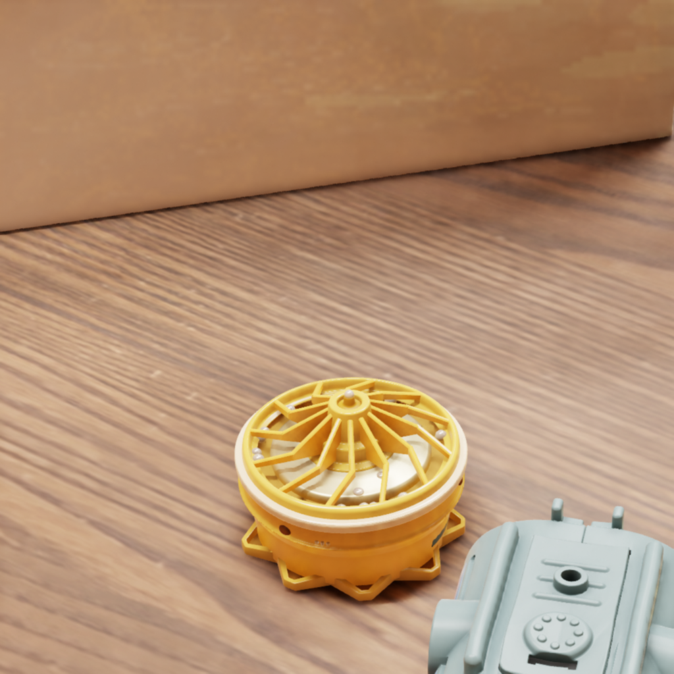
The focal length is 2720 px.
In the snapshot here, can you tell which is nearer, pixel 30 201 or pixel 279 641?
pixel 279 641

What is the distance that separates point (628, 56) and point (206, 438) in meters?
0.167

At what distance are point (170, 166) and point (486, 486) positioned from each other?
0.140 meters

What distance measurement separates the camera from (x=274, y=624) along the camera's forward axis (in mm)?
590

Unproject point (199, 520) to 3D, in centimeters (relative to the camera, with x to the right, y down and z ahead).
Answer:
(-3.1, 4.2, 61.8)

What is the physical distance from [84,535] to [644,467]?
130mm

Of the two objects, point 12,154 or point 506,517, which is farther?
point 12,154

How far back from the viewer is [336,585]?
597mm

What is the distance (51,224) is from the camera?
0.715 metres

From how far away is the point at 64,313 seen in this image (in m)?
0.683

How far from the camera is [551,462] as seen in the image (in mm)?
632

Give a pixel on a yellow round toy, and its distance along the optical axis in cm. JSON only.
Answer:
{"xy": [343, 492], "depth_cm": 58.5}

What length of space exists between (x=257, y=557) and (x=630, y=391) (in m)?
0.106

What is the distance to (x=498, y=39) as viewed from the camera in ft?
2.328

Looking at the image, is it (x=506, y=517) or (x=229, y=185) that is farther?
(x=229, y=185)

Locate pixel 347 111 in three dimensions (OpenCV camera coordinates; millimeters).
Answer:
(3, -59, 712)

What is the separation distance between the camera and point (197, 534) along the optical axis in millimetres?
614

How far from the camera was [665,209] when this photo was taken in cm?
71.4
